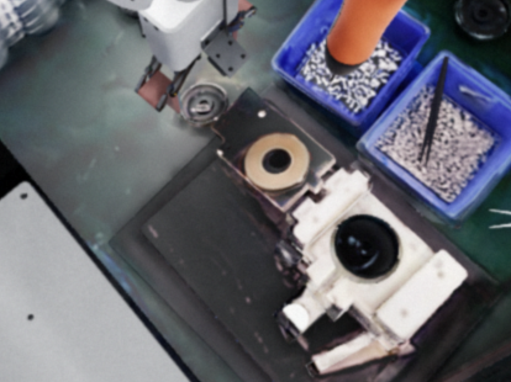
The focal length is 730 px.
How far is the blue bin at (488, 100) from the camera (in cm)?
75.0
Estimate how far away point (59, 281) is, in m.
1.153
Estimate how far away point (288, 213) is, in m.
0.698
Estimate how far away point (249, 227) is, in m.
0.777
